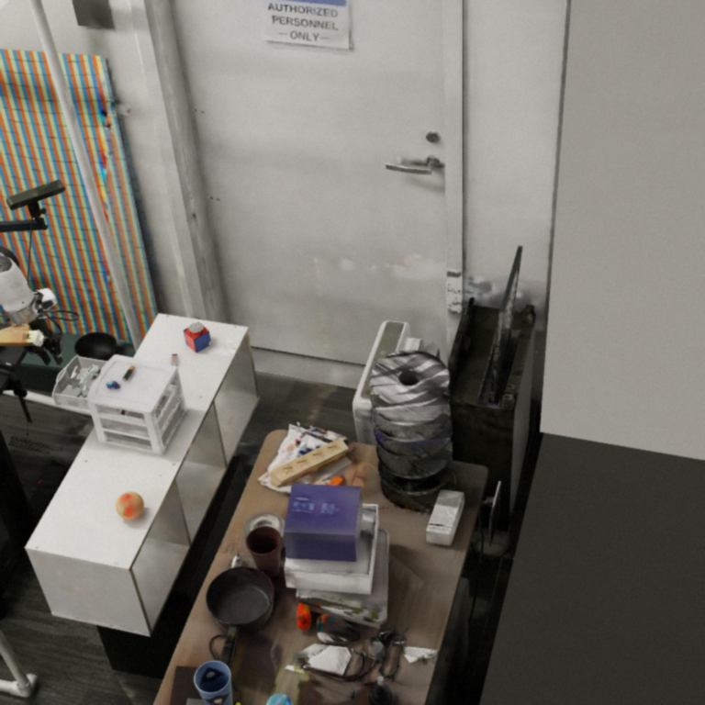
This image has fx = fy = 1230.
[INFO] viewer distance to the black frying pan at column 245, row 612: 3.1 meters.
[INFO] line length the spot at column 168, row 384 to the flat gray container at column 354, row 604: 0.8 meters.
[INFO] Euclidean the white box at column 361, row 581–the black frying pan at column 245, row 612: 0.3 meters.
[INFO] straight-line distance the spot at column 35, row 47 to the filament spool at column 412, row 397: 1.8 meters.
